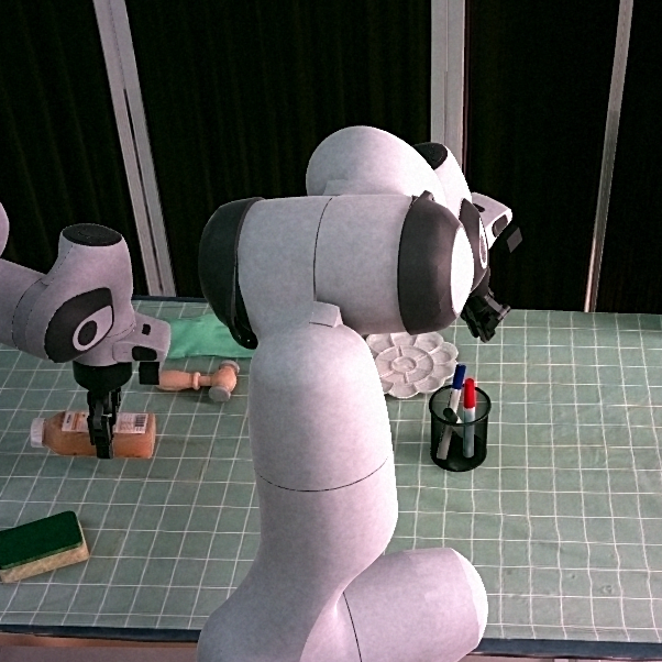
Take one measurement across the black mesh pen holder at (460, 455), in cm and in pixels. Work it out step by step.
True span ≈ 8.0 cm
Opposite edges: (431, 428), (487, 428)
Span in pixels = 487 - 431 = 56 px
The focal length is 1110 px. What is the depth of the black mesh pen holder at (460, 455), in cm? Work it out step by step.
Depth = focal length * true span / span in pixels = 1110 * 8.0 / 56 = 158.6 cm
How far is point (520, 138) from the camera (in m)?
2.015
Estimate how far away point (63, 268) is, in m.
1.319
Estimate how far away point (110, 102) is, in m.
1.944
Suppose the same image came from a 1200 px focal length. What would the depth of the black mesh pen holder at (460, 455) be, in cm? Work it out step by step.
Depth = focal length * true span / span in pixels = 1200 * 8.0 / 56 = 171.4 cm
